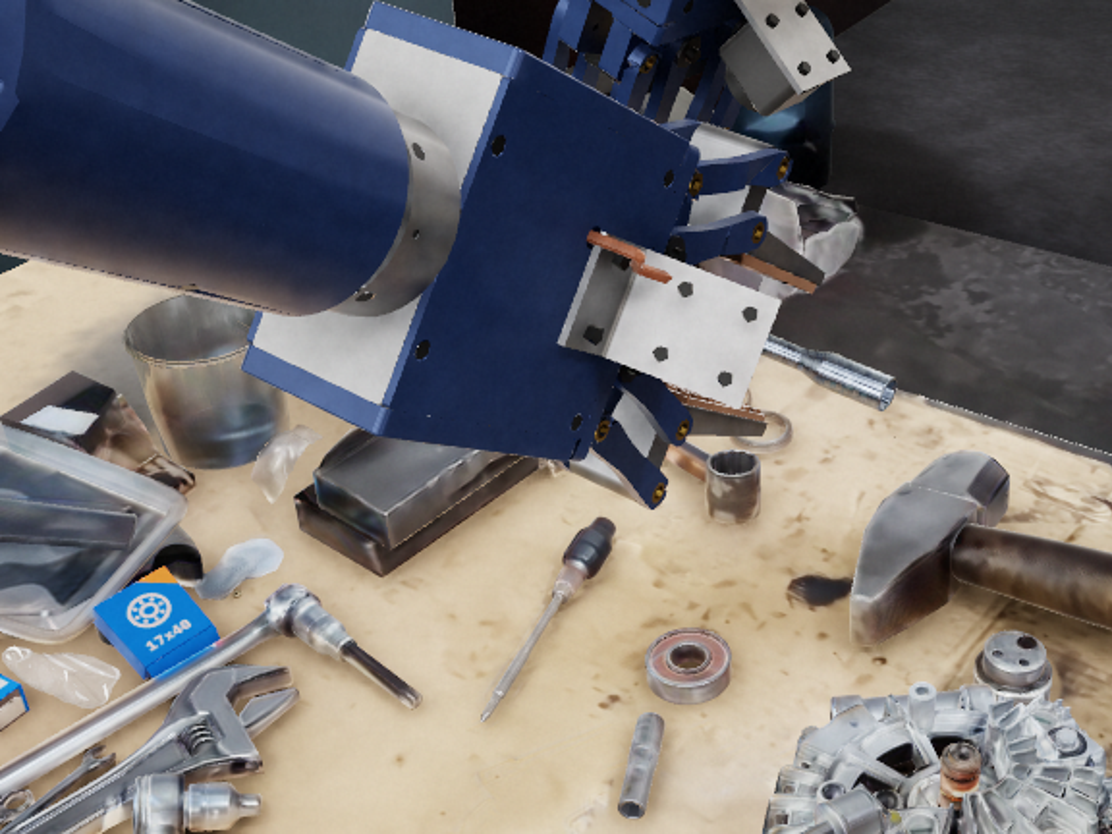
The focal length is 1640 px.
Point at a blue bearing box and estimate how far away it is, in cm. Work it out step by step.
Position in the image: (151, 645)
Edges: (116, 647), (194, 601)
Span in pixels = sqrt((194 - 116)**2 + (647 - 601)**2) = 91 px
True span ~ 4.0 cm
Distance = focal length * true span / span in pixels = 1640 * 4.0 / 91 = 72.1 cm
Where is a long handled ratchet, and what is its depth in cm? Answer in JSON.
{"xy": [296, 611], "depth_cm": 77.8}
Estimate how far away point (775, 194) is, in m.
2.416
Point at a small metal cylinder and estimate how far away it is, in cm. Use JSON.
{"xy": [639, 753], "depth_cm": 70.1}
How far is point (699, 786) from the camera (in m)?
0.701
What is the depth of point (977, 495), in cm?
81.4
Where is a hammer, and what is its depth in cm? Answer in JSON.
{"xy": [939, 553], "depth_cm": 77.8}
